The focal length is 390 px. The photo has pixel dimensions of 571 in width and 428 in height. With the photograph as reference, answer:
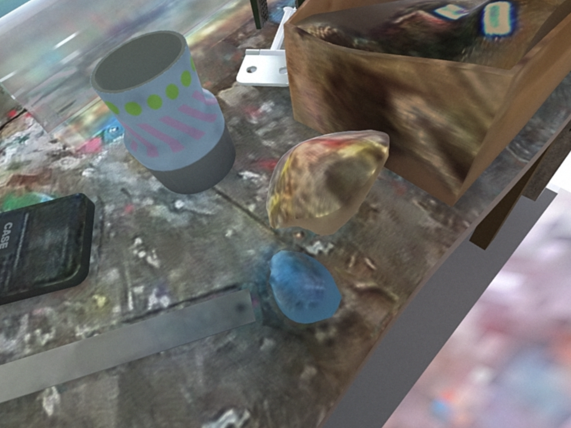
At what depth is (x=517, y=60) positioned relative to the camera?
0.855 ft

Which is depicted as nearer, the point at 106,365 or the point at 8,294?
the point at 106,365

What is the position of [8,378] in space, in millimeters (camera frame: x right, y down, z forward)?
(-185, 110, 262)

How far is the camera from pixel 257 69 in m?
0.360

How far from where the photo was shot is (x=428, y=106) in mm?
231

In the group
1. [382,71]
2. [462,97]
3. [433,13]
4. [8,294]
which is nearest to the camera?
[462,97]

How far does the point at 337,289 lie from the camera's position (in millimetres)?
262

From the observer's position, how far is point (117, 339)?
26.5 centimetres

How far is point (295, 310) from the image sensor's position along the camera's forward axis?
0.257 metres

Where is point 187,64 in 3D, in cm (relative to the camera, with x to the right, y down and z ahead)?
(-6.7, -10.3, 26.7)

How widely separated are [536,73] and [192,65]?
214 millimetres

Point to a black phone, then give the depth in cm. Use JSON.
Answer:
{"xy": [46, 242], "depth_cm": 30.6}

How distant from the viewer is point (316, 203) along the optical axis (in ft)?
0.755

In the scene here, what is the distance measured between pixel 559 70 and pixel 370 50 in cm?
12.9

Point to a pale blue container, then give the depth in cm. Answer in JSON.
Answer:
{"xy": [194, 157], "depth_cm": 29.5}

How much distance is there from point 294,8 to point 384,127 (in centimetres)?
23.8

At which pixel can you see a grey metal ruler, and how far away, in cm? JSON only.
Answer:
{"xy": [178, 324], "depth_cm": 26.4}

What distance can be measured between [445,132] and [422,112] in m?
0.018

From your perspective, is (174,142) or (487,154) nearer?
(487,154)

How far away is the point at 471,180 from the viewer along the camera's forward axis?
0.905 feet
